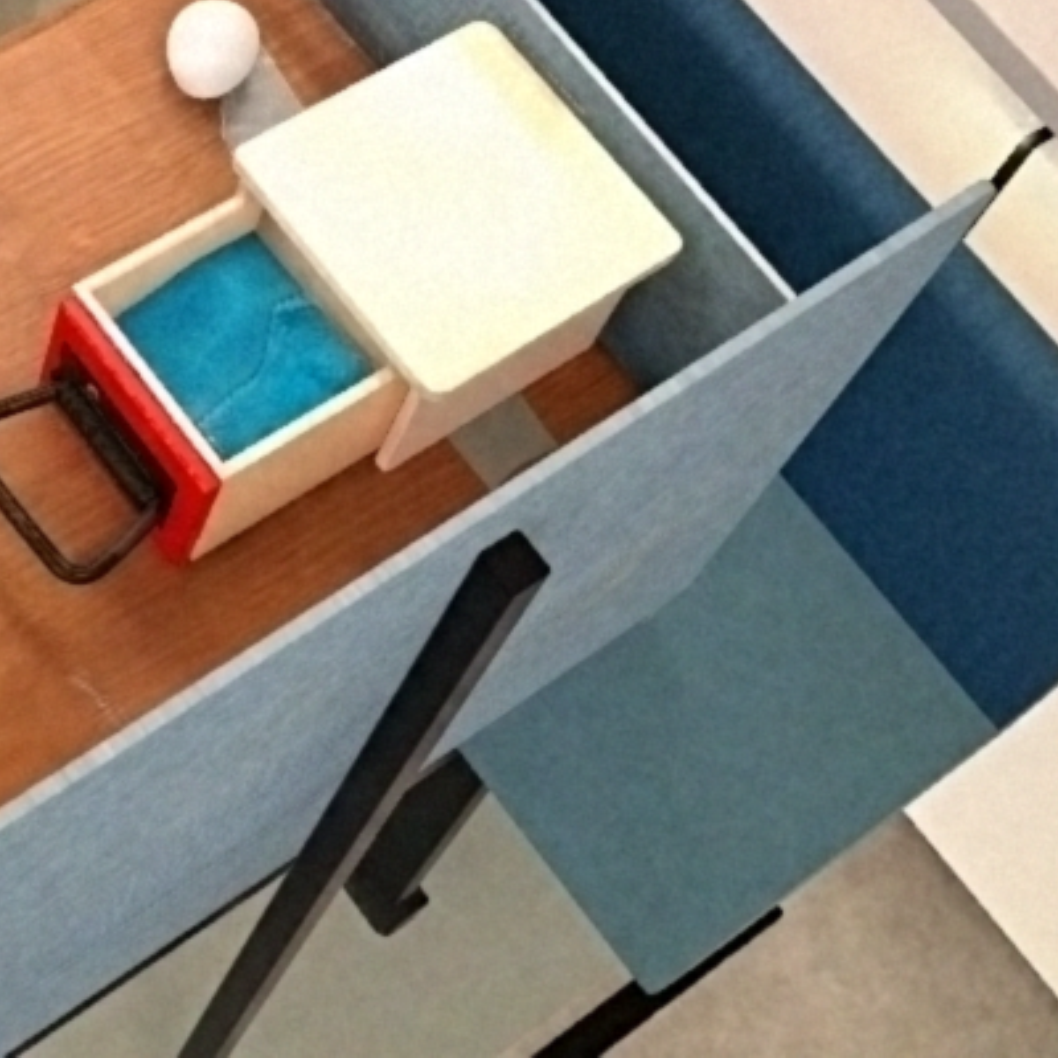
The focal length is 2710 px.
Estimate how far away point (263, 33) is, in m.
1.43
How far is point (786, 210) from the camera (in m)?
1.50
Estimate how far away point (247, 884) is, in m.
1.31
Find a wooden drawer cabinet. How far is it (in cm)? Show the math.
Pixel: (519, 279)
Opposite edges: (380, 71), (542, 376)
Span in pixels = sqrt((542 - 380)**2 + (376 - 71)**2) = 345 px
Physical span ~ 17.1 cm
Distance = focal length * physical span / span in pixels = 2710 * 17.1 / 345 = 134.3 cm
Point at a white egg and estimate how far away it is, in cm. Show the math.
Pixel: (223, 27)
Opposite edges: (212, 0), (212, 97)
Span in pixels = 97 - 0 = 97 px
Physical span ~ 5.0 cm
Distance = focal length * physical span / span in pixels = 2710 * 5.0 / 97 = 139.7 cm
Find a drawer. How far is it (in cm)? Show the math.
Pixel: (302, 450)
Opposite edges: (95, 273), (248, 525)
Span in pixels = sqrt((248 - 95)**2 + (525 - 273)**2) = 295 px
Physical span ~ 14.0 cm
Distance = focal length * physical span / span in pixels = 2710 * 14.0 / 295 = 128.6 cm
